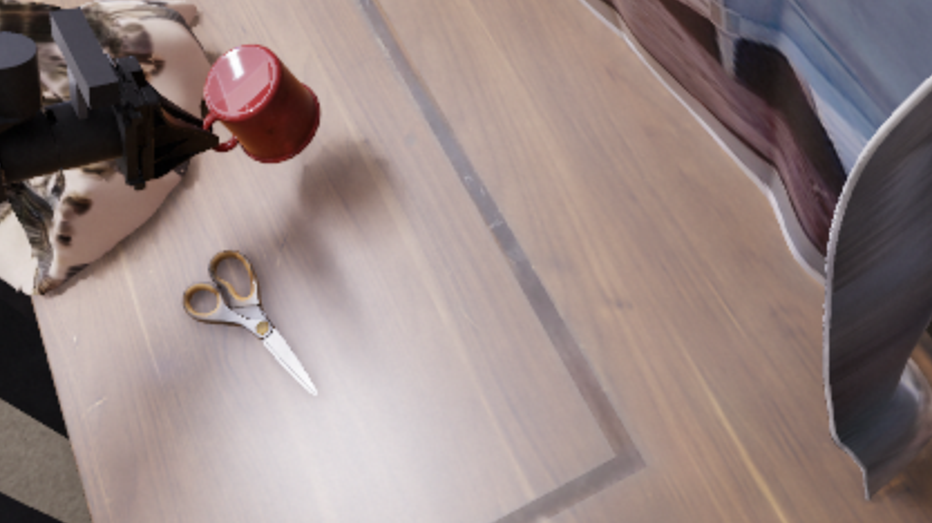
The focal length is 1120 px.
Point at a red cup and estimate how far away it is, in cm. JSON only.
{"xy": [262, 130], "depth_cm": 104.0}
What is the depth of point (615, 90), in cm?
110.2
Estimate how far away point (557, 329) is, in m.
1.018
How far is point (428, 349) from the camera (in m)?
1.048
